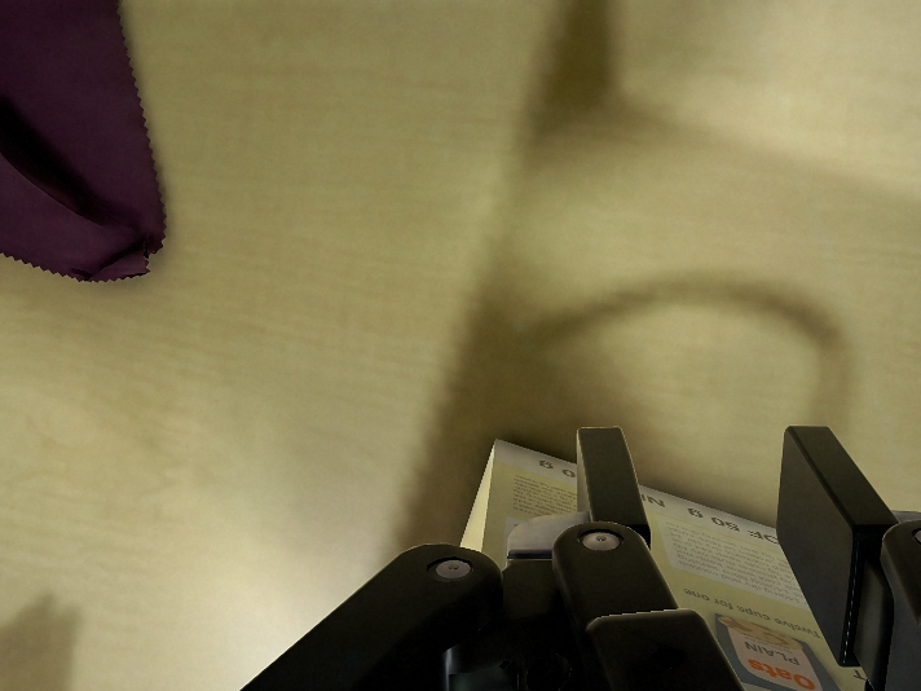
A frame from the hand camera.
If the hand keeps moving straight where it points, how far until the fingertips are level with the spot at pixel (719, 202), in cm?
~24.3 cm
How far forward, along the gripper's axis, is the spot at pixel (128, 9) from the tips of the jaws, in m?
~0.256 m
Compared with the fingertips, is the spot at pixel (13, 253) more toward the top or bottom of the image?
Top
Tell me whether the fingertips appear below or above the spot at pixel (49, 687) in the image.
Above
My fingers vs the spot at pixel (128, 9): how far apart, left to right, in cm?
Left 18.1 cm
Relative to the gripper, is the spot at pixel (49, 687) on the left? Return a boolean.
True
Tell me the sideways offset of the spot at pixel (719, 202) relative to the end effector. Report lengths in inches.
Right 2.0 in
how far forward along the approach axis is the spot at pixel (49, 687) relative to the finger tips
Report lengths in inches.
~9.1 in
